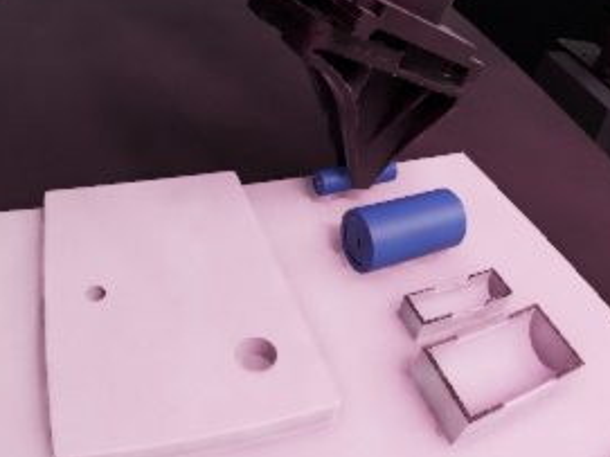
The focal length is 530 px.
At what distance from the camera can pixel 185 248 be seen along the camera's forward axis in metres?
0.245

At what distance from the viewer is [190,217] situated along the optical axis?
0.856 ft

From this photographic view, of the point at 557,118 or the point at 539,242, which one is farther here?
the point at 557,118

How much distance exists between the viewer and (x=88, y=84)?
0.383 meters

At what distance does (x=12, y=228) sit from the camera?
252 millimetres

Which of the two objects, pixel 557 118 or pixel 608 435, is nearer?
pixel 608 435

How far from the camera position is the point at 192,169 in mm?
322

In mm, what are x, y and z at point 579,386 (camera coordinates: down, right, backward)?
(80, 128, -224)

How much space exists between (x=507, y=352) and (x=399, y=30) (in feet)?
0.499

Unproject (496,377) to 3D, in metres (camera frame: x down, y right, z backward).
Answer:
(0.070, 0.086, -0.226)

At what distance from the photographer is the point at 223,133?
14.00 inches

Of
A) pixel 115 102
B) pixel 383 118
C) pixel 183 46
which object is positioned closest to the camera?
pixel 383 118

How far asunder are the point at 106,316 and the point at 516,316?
176mm

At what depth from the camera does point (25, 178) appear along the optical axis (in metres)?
0.291

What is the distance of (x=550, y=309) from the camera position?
0.259 metres

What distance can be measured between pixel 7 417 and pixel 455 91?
0.246 meters

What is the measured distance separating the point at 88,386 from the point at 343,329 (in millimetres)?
112

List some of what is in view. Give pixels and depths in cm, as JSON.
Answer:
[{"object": "large blue cylinder", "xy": [397, 239], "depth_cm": 25.0}]
